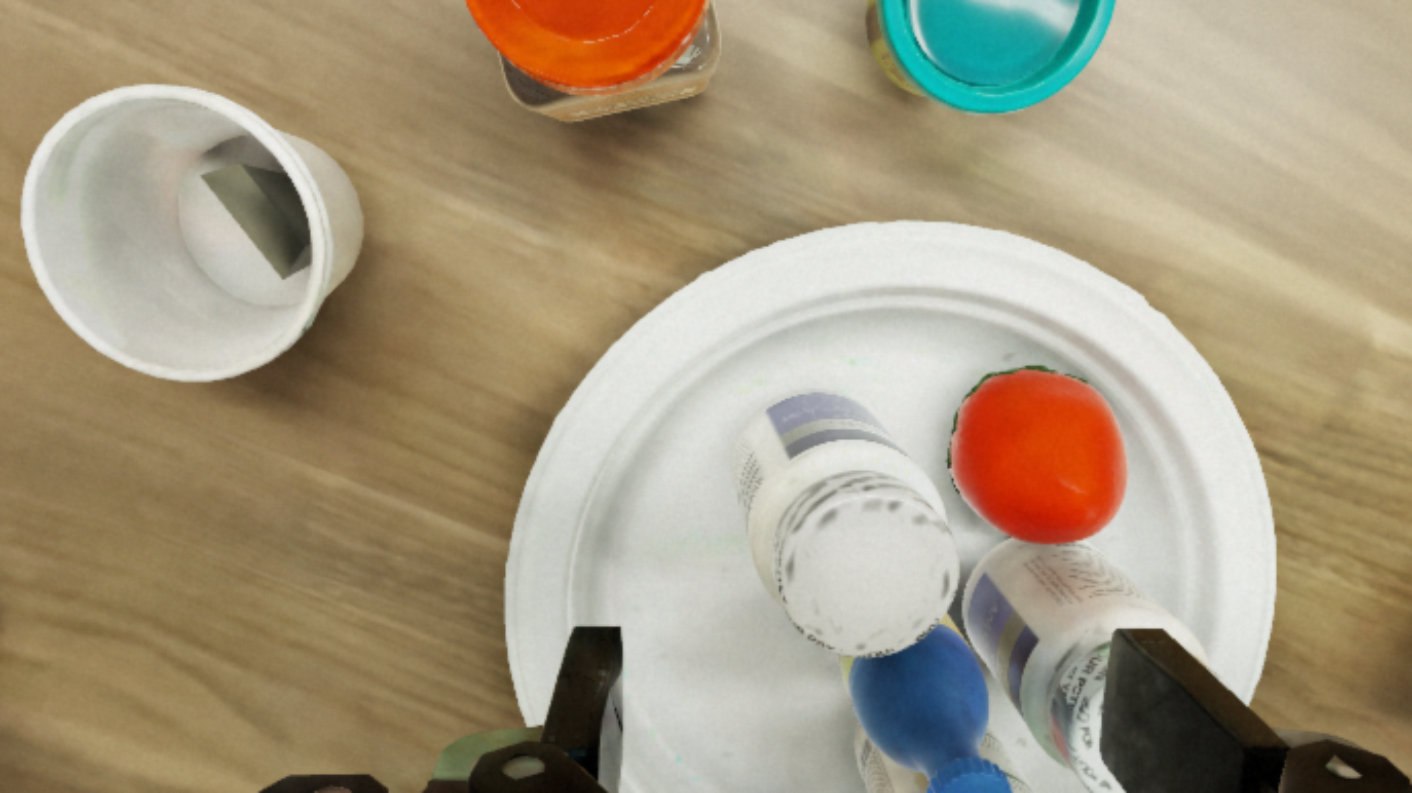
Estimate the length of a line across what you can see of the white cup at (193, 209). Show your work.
Real size ≈ 6.2 cm
Endpoints: (114, 359), (247, 109)
Size in pixels = sqrt((247 - 114)^2 + (359 - 109)^2) = 283 px
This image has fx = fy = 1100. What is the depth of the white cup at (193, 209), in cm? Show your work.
Distance = focal length * real size / size in pixels = 1100 * 6.2 / 283 = 24.1 cm
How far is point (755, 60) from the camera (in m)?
0.29
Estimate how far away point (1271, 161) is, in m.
0.30
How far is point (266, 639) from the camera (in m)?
0.33
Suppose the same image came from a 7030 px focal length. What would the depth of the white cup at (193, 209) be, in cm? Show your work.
Distance = focal length * real size / size in pixels = 7030 * 6.2 / 283 = 154.0 cm
